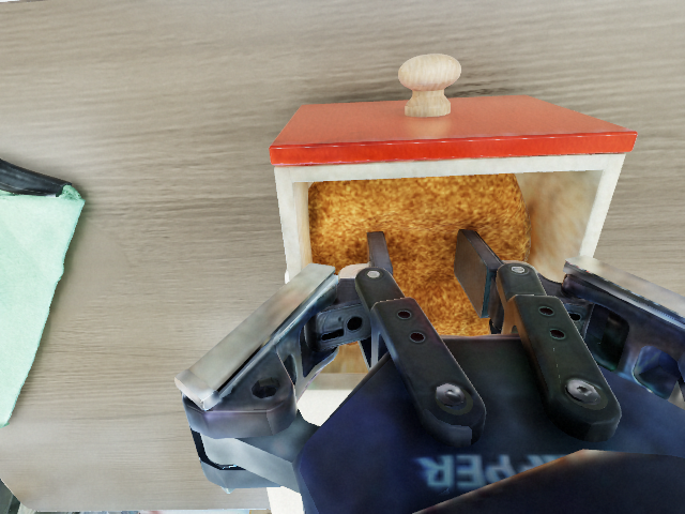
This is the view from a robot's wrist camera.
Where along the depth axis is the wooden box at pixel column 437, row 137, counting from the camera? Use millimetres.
120 mm.
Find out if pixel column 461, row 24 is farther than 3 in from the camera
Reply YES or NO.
YES.
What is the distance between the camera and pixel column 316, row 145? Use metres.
Somewhere near 0.120 m.
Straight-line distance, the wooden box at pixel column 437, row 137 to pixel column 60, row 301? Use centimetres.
approx 28.7 cm
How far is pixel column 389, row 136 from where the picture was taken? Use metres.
Looks like 0.125 m.
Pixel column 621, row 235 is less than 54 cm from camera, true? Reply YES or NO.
YES.
